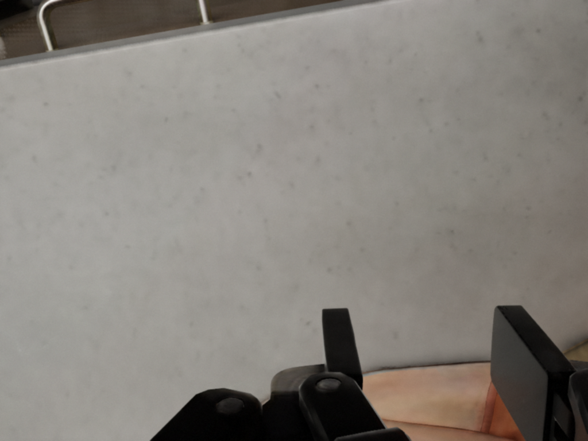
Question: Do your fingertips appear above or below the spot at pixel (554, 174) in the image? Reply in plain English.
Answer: The fingertips appear below the spot at pixel (554, 174) in the image.

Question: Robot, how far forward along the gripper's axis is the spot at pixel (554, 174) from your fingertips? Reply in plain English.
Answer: 169 millimetres from the fingertips.

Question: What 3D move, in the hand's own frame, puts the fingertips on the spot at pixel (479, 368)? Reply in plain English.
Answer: Roughly 74 millimetres right, 106 millimetres down and 183 millimetres forward.

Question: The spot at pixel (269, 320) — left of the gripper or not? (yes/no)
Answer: yes

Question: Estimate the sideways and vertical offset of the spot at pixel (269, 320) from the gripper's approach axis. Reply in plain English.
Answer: In the tool frame, pointing the fingers straight at the spot at pixel (269, 320) calls for a shift of 45 millimetres left and 78 millimetres down.

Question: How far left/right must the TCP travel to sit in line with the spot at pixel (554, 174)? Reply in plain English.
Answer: About 99 millimetres right, I think.

